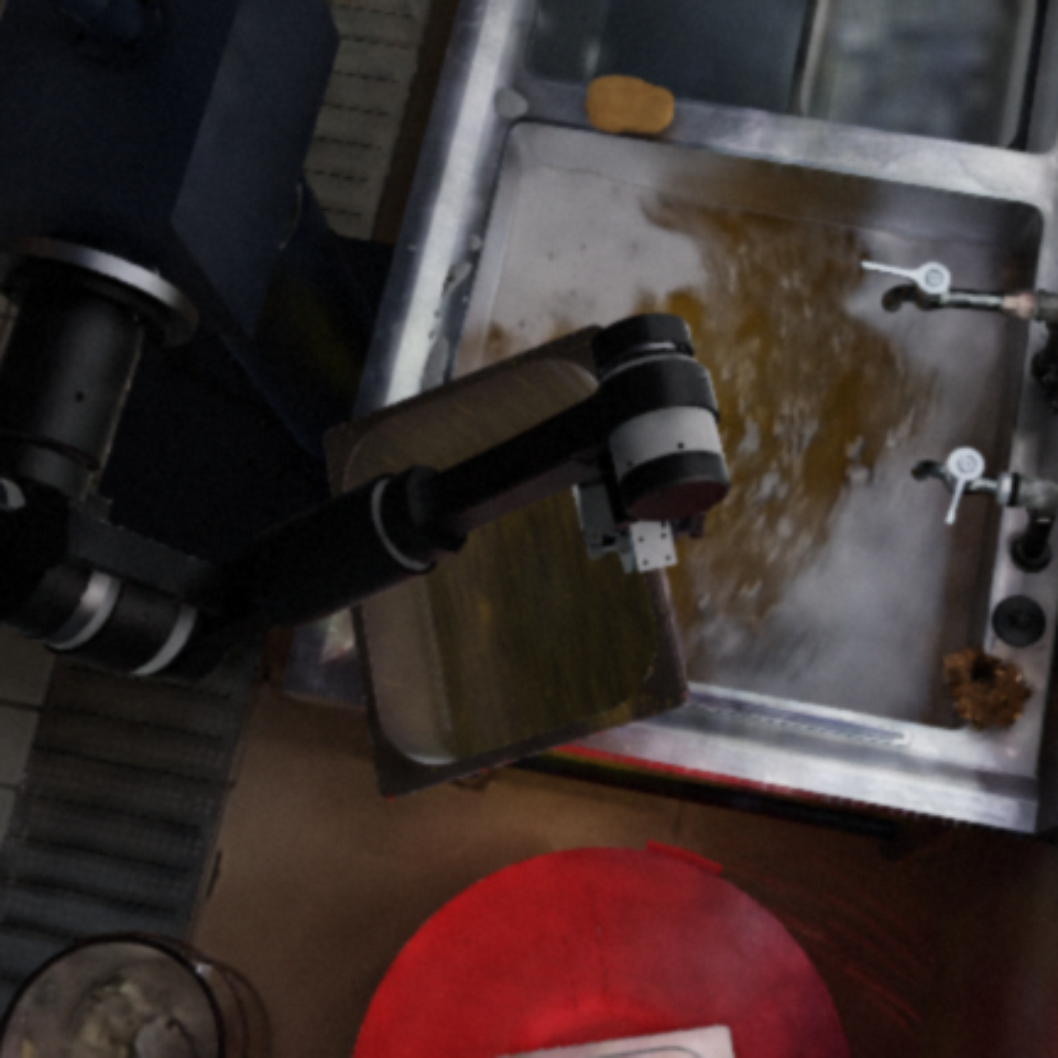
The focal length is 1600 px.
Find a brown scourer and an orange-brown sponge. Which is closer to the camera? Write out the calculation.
Brown scourer: pixel (975, 686), depth ≈ 137.0 cm
Orange-brown sponge: pixel (613, 96), depth ≈ 153.3 cm
Compare the depths: 137.0 < 153.3
Closer to the camera: brown scourer
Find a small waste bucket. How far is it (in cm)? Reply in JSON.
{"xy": [42, 1015], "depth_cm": 190.6}
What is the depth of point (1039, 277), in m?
1.500
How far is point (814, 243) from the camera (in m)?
1.630
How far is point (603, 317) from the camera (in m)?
1.609
